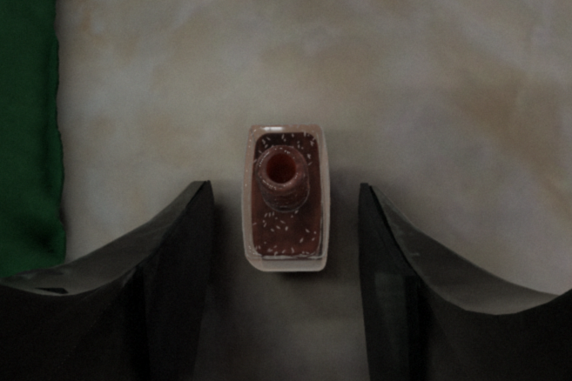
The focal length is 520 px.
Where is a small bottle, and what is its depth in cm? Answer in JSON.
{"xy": [277, 203], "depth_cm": 11.5}
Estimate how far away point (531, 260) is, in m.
0.147
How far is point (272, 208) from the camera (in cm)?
12.1
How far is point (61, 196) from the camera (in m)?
0.153
